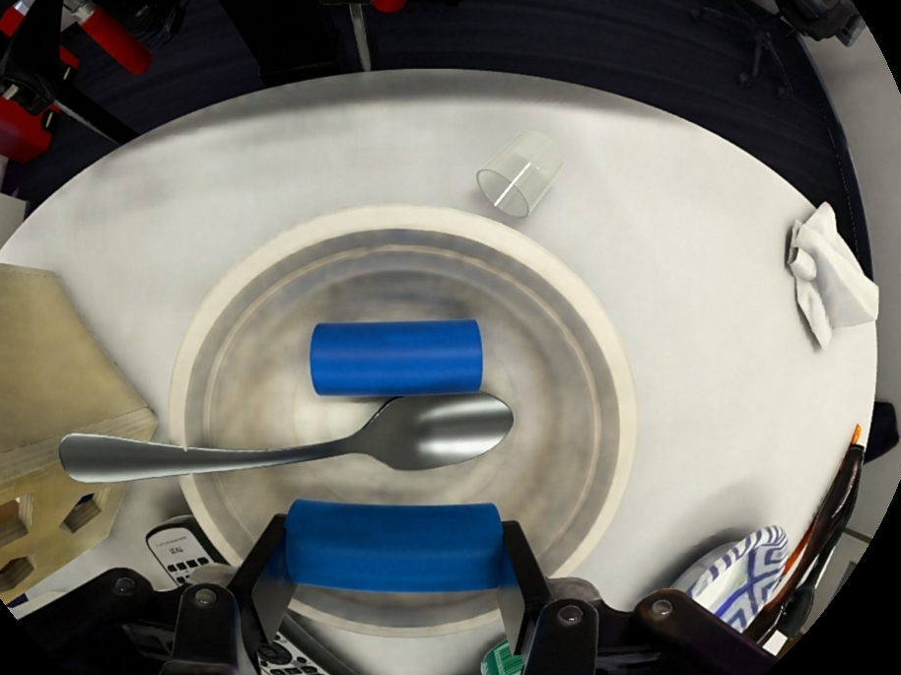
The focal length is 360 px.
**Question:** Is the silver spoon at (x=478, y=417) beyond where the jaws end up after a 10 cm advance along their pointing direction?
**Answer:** No.

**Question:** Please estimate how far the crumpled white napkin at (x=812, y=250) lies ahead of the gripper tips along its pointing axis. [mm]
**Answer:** 48 mm.

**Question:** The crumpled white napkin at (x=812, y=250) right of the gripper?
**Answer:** Yes.

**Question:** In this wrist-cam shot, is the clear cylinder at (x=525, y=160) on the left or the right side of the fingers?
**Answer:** Right.

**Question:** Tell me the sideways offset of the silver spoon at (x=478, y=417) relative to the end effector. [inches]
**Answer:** Right 1.3 in.

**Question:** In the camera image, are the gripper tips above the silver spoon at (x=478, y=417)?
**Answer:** No.

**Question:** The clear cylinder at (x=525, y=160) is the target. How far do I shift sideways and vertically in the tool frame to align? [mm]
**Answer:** Right 50 mm and up 129 mm.

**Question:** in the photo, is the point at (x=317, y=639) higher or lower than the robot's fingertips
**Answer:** Lower.

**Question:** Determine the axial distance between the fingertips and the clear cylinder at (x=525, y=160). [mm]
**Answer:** 37 mm.

